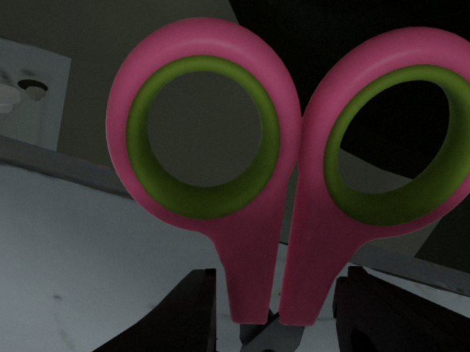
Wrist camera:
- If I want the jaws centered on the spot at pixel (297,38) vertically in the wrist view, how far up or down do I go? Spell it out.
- thirty-four millimetres up
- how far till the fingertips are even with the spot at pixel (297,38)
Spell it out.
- one hundred sixty-three millimetres
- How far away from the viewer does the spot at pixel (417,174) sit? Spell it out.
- two hundred thirty-six millimetres
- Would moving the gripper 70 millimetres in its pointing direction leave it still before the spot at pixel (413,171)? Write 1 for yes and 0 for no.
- 1
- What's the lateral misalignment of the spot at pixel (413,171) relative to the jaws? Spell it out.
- eighty-eight millimetres to the right
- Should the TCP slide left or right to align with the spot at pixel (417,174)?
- right
